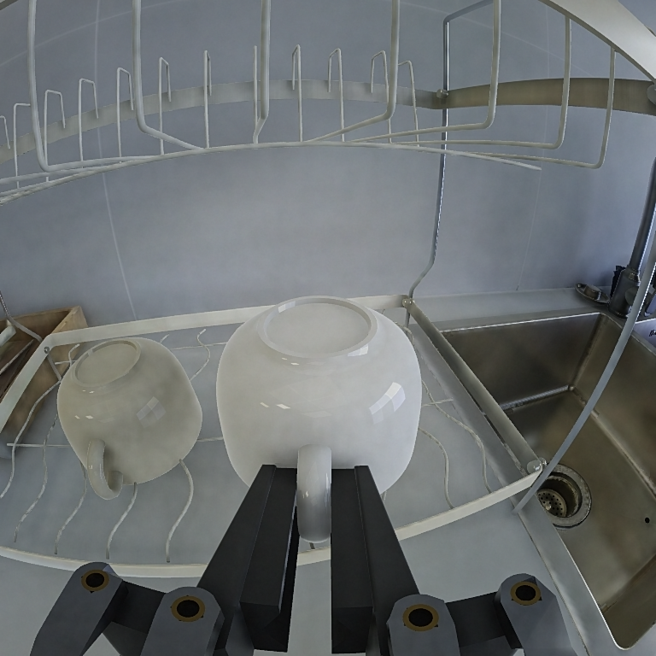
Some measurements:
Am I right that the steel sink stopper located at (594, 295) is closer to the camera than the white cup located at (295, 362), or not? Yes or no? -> no
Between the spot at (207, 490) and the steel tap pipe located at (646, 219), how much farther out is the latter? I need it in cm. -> 13.0
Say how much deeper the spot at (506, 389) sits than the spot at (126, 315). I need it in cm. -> 7.6
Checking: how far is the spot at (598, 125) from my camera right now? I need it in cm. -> 35.1
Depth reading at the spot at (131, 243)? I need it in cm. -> 35.2
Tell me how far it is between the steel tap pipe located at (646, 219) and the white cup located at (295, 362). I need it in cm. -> 60.9
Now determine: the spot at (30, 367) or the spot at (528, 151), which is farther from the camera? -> spot at (528, 151)
